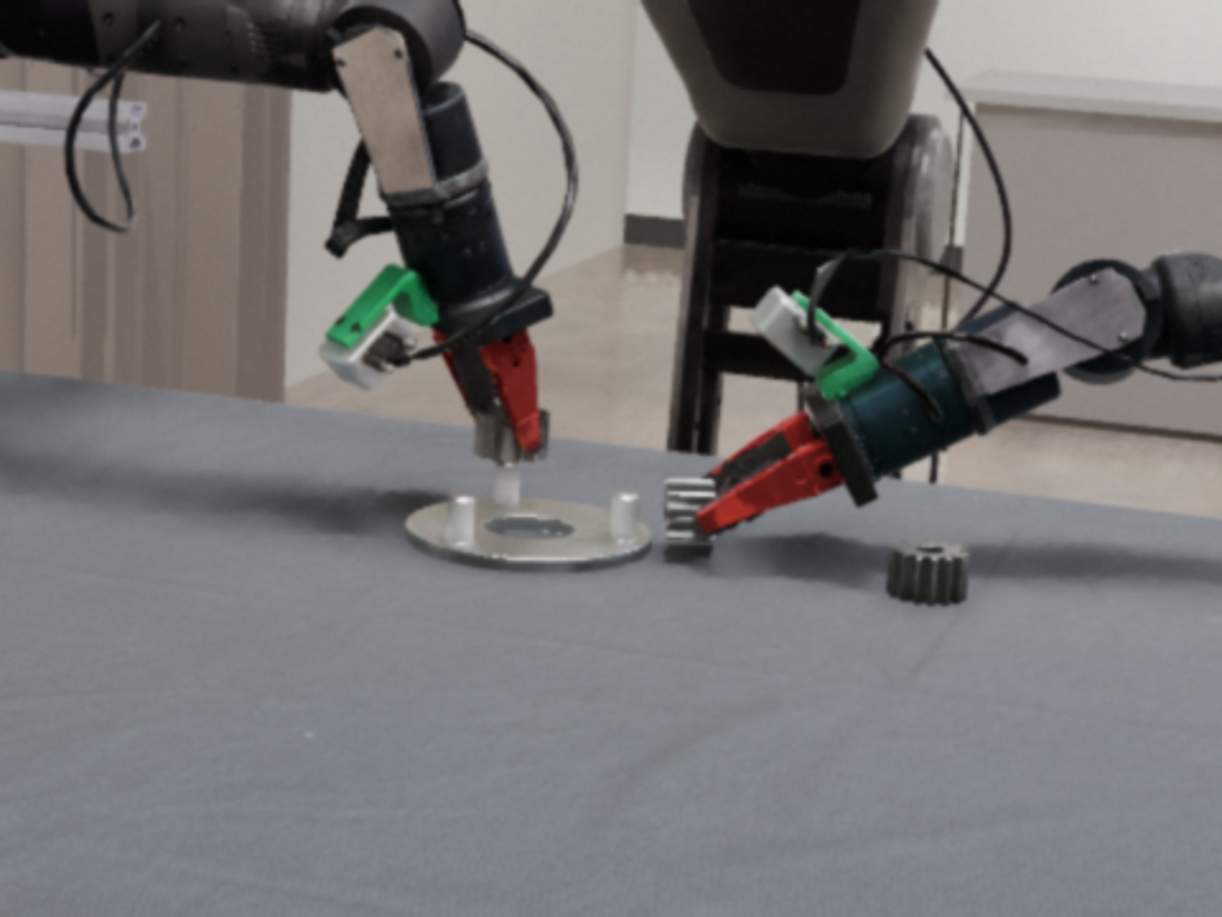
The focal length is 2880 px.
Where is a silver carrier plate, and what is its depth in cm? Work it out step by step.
Position in the image: (472, 543)
Edges: (409, 517), (638, 517)
Apparent size = 638 - 409 = 229 px
True size ≈ 13.2 cm
Distance = focal length · true size / apparent size = 2880 · 13.2 / 229 = 166.0 cm
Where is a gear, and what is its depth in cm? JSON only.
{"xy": [505, 447], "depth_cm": 162.9}
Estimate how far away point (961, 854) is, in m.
1.156
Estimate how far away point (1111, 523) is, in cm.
171.6
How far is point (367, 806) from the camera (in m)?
1.177
